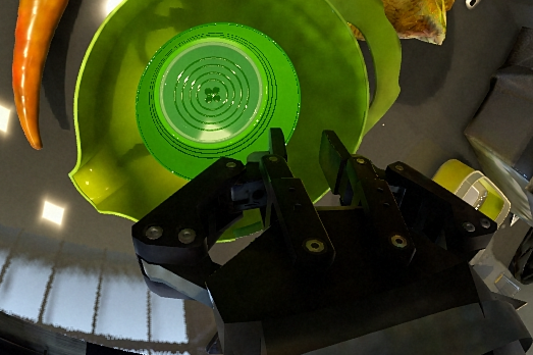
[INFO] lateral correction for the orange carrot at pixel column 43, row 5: left
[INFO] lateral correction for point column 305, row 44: right
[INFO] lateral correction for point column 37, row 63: left
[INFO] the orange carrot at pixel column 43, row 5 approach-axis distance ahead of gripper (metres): 0.02
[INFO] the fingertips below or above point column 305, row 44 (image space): below
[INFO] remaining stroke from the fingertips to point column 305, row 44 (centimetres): 7
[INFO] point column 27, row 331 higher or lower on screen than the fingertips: lower
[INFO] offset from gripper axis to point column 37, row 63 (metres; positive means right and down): (-0.18, -0.06)
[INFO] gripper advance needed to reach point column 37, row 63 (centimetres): 2
